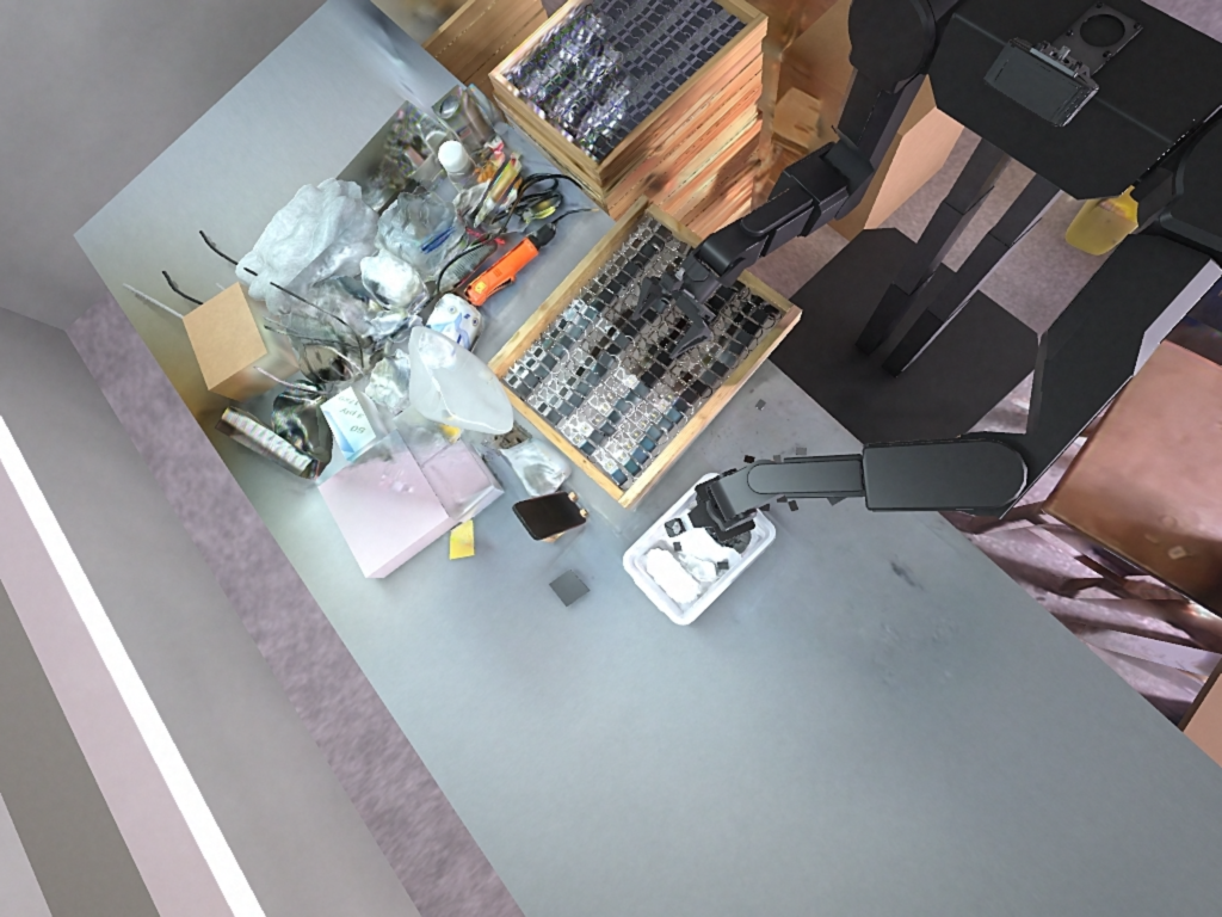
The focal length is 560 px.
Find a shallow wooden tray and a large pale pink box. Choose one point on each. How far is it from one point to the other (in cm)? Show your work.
Shallow wooden tray: pixel (562, 442), depth ≈ 104.0 cm
Large pale pink box: pixel (408, 506), depth ≈ 109.4 cm
Offset across the image ≈ 32.9 cm
Depth offset = 109.4 − 104.0 = 5.4 cm
Distance = √(offset across the image² + depth offset²) = √(32.9² + 5.4²) = 33.3 cm
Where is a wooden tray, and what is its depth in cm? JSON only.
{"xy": [596, 112], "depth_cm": 120.7}
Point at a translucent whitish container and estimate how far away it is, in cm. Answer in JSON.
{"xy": [443, 375], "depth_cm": 103.5}
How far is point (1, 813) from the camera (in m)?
1.135
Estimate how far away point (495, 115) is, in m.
1.255
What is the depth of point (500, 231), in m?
1.192
